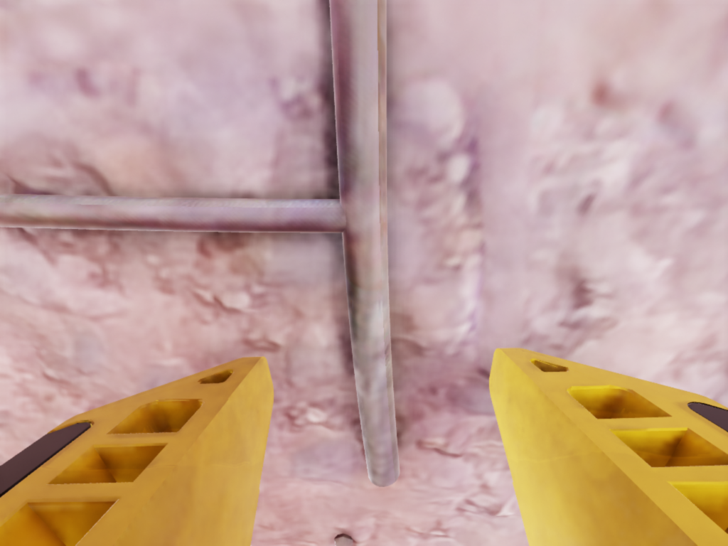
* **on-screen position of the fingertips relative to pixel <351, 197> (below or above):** below
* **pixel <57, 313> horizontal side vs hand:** left
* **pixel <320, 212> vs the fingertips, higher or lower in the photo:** higher
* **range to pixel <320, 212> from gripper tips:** 4 cm
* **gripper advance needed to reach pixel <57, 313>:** 2 cm
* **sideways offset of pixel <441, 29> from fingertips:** 1 cm to the right
